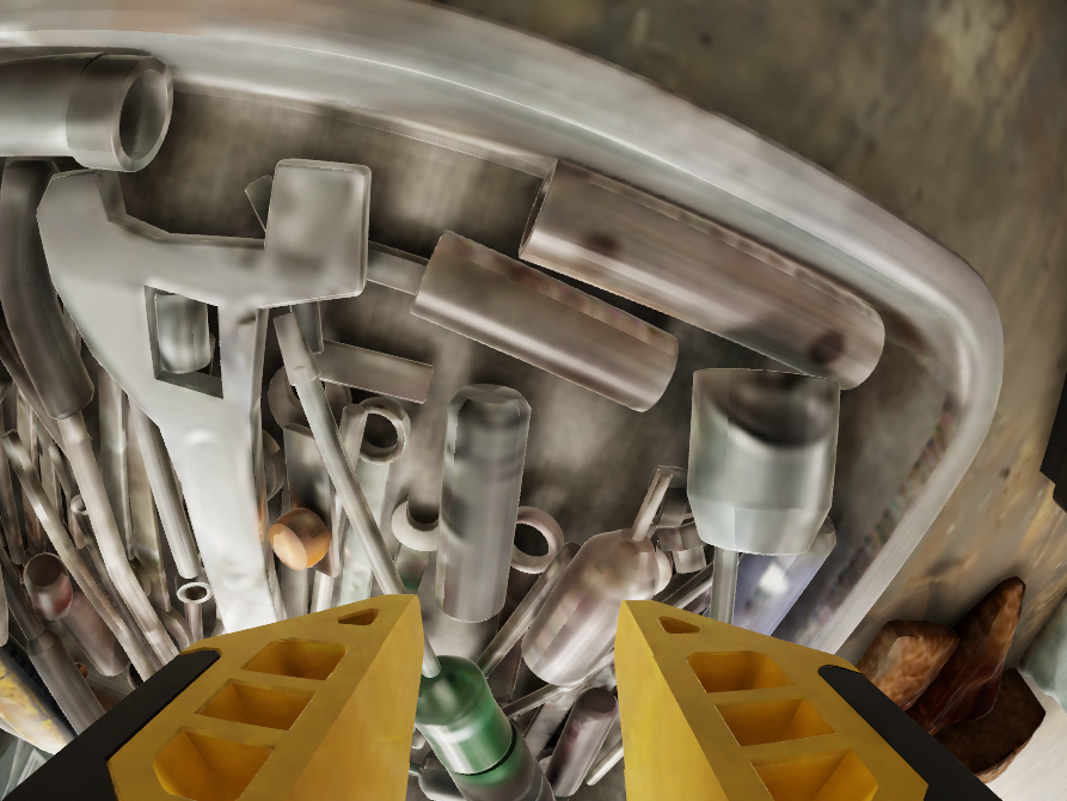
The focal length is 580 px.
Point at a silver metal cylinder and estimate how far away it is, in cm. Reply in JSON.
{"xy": [754, 475], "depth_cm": 11.7}
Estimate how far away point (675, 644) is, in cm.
7.3
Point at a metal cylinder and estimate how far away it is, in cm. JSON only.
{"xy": [448, 281], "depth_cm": 11.6}
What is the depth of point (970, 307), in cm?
10.3
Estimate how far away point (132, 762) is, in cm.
4.0
